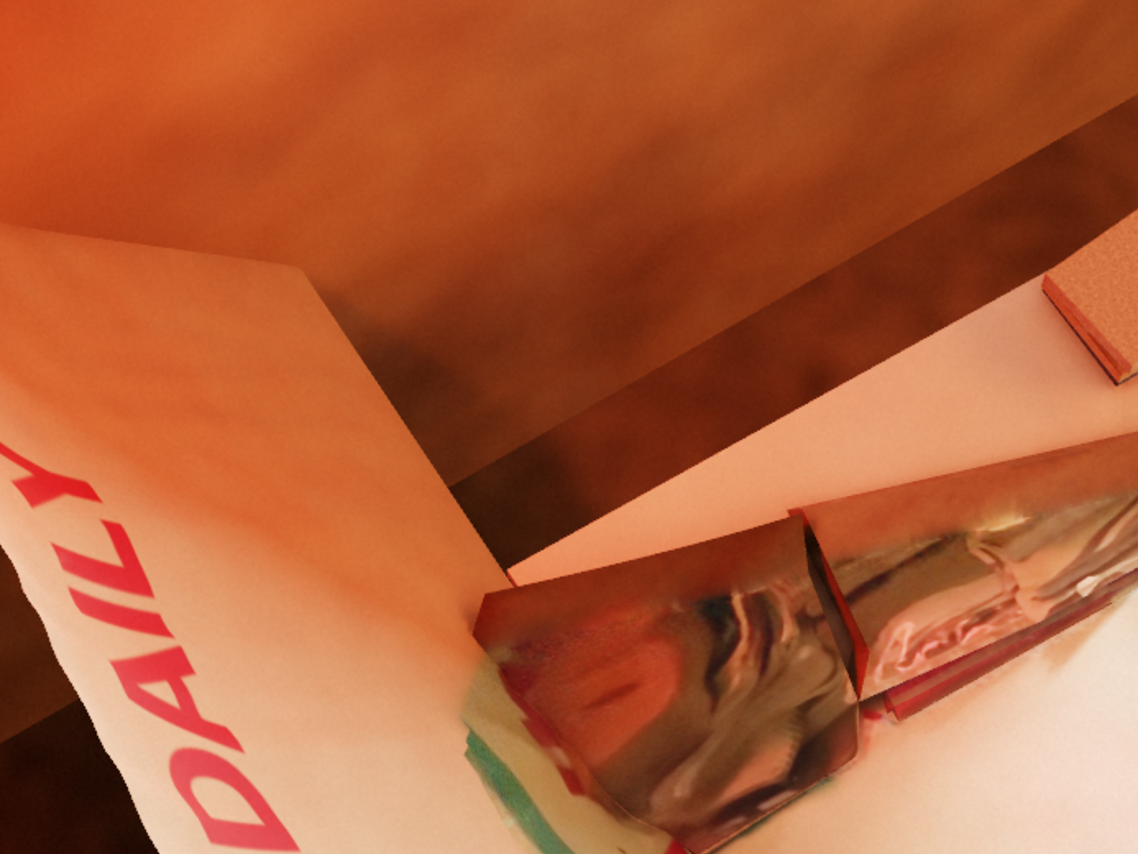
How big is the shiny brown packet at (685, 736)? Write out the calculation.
Real size ≈ 26.5 cm
Endpoints: (632, 560), (717, 842)
Size in pixels = √((717 − 632)² + (842 − 560)²) = 295 px
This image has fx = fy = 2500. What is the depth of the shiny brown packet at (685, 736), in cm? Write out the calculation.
Distance from the camera = focal length × real size / size in pixels = 2500 × 26.5 / 295 = 224.6 cm
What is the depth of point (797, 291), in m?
3.300
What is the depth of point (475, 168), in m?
2.556
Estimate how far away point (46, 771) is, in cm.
310.0
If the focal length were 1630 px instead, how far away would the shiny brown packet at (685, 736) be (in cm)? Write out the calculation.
Distance from the camera = focal length × real size / size in pixels = 1630 × 26.5 / 295 = 146.4 cm
